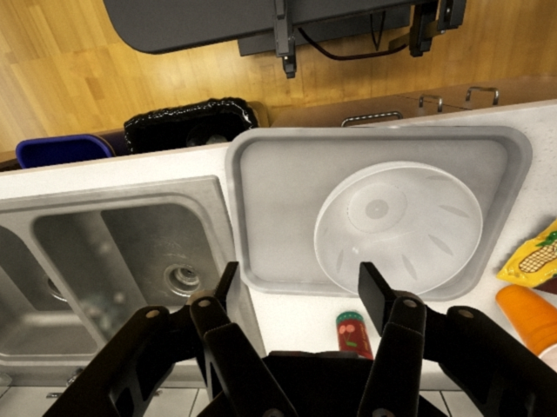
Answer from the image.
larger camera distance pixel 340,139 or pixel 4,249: pixel 4,249
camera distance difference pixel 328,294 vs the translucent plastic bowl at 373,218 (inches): 2.6
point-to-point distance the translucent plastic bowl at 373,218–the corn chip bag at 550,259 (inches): 10.7
